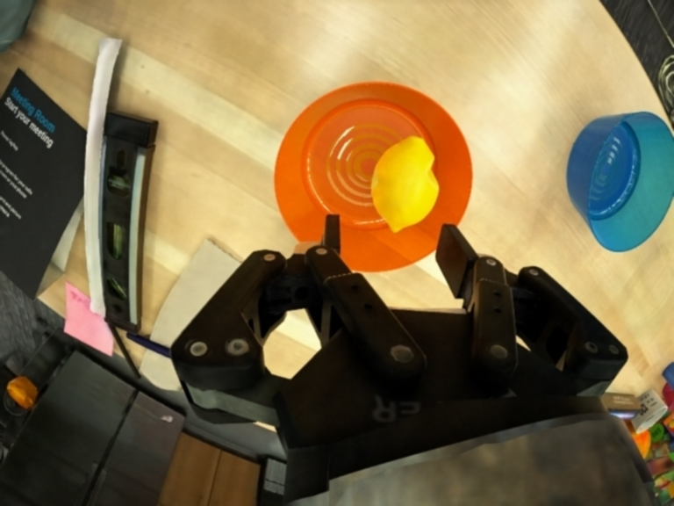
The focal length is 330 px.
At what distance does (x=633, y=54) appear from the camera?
6.73 inches

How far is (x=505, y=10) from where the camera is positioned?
6.79 inches

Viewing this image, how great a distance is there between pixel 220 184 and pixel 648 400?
79.2cm

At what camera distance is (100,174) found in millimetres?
215

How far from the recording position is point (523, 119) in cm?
21.2

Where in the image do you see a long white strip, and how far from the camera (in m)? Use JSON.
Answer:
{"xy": [90, 191], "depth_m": 0.218}

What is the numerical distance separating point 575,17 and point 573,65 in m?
0.042

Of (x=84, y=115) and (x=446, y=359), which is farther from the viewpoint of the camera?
(x=84, y=115)

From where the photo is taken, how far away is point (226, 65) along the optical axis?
19.7 cm

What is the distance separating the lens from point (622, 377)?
38.1 cm

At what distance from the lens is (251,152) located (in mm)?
228

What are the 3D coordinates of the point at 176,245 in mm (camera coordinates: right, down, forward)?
(-138, -6, 265)

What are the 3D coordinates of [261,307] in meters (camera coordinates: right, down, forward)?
(-0.028, 0.020, 0.120)

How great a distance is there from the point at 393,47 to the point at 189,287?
258 millimetres

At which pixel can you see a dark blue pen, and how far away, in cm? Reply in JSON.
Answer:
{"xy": [142, 342], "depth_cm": 30.9}

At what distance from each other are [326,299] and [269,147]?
16.0cm

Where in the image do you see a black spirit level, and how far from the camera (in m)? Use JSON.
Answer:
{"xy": [121, 294], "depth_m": 0.276}

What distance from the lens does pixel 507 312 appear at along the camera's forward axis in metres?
0.088

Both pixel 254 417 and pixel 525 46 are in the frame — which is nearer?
pixel 254 417

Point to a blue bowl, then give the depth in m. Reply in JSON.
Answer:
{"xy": [622, 166], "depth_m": 0.219}

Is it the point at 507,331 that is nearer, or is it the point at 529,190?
the point at 507,331
